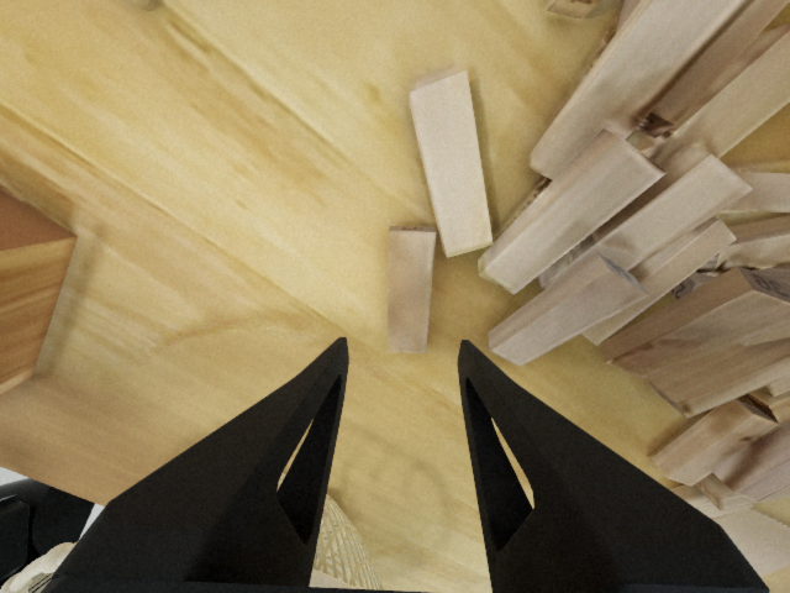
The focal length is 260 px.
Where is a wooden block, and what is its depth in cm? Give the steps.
Location: (689, 326)
Opposite edges: (686, 295), (708, 354)
Size in pixels = √((708 − 686)² + (354 − 295)²) = 63 px
Physical size ≈ 2.9 cm
Distance = focal length × physical size / size in pixels = 260 × 2.9 / 63 = 12.0 cm
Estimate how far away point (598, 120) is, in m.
0.091
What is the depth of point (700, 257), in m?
0.110
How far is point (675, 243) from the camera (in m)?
0.112
